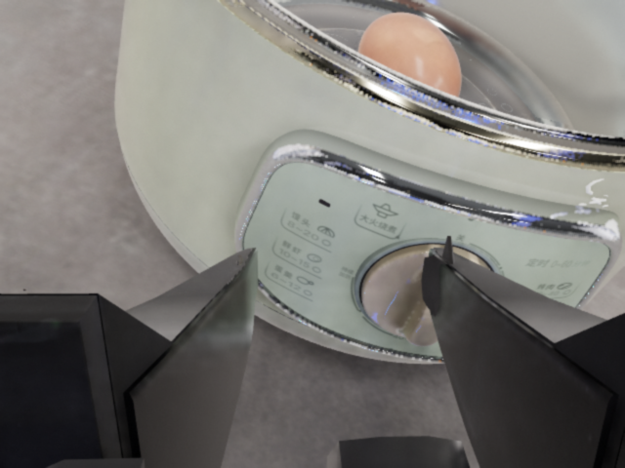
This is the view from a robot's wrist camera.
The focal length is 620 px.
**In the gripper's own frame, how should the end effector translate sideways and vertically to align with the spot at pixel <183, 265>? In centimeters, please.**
In gripper coordinates, pointing the fingers straight at the spot at pixel <183, 265> calls for a shift of 6.3 cm to the left and 5.3 cm down.

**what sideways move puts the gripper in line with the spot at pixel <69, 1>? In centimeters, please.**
Measured sideways from the fingers, the position of the spot at pixel <69, 1> is 14.8 cm to the left.

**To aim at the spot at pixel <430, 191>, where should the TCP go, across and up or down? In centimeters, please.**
For a straight-on approach to the spot at pixel <430, 191>, shift the end effector 2.4 cm to the right and 1.1 cm up.

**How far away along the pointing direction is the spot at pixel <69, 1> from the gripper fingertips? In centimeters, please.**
Along where the gripper points, the separation between its tips and the spot at pixel <69, 1> is 25.8 cm.

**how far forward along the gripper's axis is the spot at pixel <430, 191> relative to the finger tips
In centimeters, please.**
Only counting the approach direction, the spot at pixel <430, 191> is forward of the fingertip plane by 2.6 cm.

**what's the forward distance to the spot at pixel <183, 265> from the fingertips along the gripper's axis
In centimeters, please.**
The forward offset of the spot at pixel <183, 265> from the gripper's fingertips along the gripper's axis is 11.7 cm.

